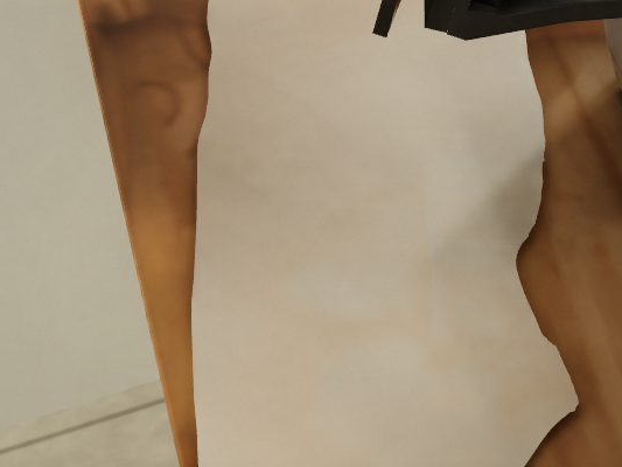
Query: Report the depth value at the point at column 367, row 443.
Result: 121 cm
Query: camera to the point at column 399, row 387 longer than camera to the point at column 303, row 100?
Result: no
Query: Which has the larger distance to the camera, the point at column 158, row 384 or the point at column 372, row 185?
Result: the point at column 158, row 384
Query: What distance separates the point at column 500, row 137 from the point at column 372, row 185?
Result: 6 cm
Query: Camera distance of the point at column 301, row 58?
Result: 144 cm
Query: How far away from the viewer does the point at column 500, row 137 sit?
Result: 135 cm
Query: dist the point at column 158, row 384 to the point at column 367, row 443?
Result: 136 cm
